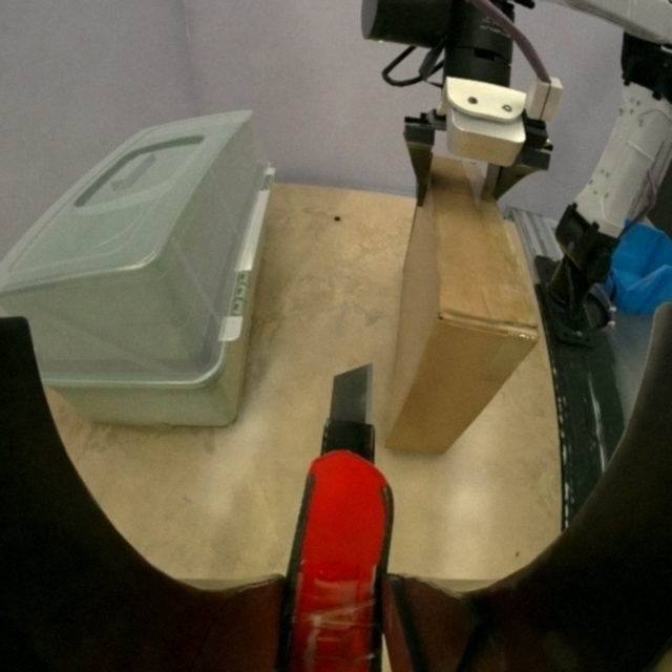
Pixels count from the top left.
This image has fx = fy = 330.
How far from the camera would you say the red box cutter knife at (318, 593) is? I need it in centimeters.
The image puts the red box cutter knife at (318, 593) at a depth of 7.9cm.
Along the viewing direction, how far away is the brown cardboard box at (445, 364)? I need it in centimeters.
Seen from the camera, the brown cardboard box at (445, 364) lies at a depth of 19.2cm.
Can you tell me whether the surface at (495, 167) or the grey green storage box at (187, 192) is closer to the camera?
Of the surface at (495, 167) and the grey green storage box at (187, 192), the camera is closer to the grey green storage box at (187, 192).
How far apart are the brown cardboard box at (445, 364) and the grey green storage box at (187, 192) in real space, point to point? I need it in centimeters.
Measured in 3D, the distance from the brown cardboard box at (445, 364) to the grey green storage box at (187, 192) is 21.7cm.
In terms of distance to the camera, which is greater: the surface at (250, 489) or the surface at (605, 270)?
In this photo, of the surface at (250, 489) and the surface at (605, 270), the more distant one is the surface at (605, 270).
